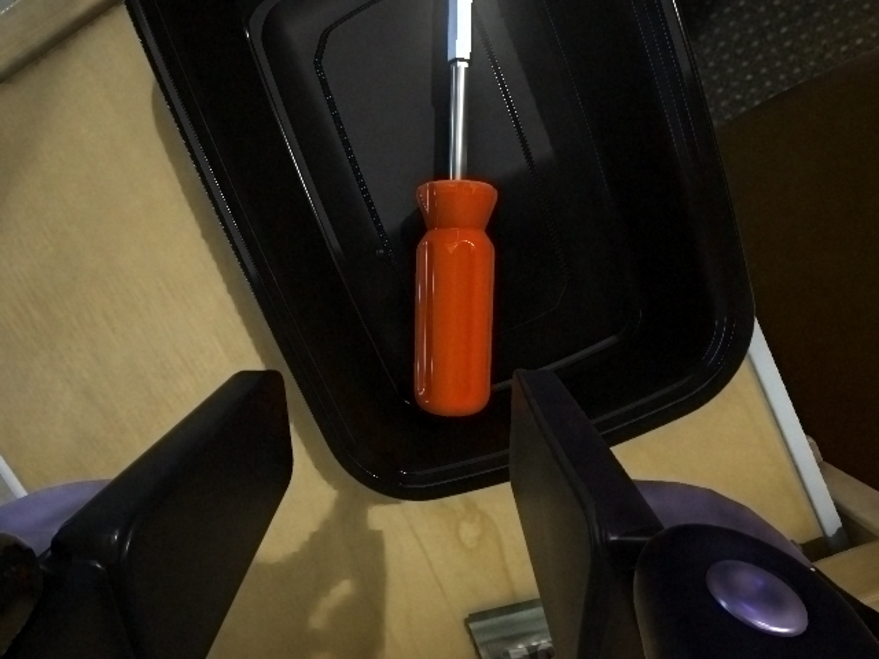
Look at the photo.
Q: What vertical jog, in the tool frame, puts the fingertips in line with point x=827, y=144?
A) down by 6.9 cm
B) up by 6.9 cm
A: B
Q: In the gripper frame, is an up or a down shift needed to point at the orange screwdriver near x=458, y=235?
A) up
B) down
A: A
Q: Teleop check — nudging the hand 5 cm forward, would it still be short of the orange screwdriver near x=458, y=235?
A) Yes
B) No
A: A
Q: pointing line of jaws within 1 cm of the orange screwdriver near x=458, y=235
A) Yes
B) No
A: B
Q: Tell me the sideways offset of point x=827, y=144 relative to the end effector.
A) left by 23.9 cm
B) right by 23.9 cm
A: B
